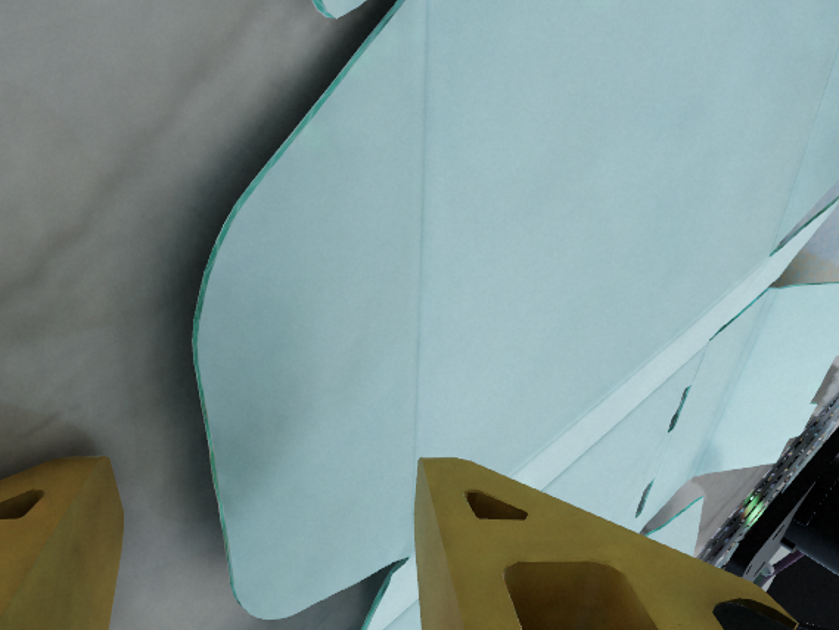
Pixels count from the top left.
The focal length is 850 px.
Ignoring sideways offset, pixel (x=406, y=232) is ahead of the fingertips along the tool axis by 0.026 meters.
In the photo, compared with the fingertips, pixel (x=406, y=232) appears higher.
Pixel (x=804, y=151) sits 0.174 meters from the gripper's fingertips.
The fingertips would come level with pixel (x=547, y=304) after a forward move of 0.049 meters.
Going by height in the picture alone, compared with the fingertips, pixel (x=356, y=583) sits lower.
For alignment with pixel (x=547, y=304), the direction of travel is right.
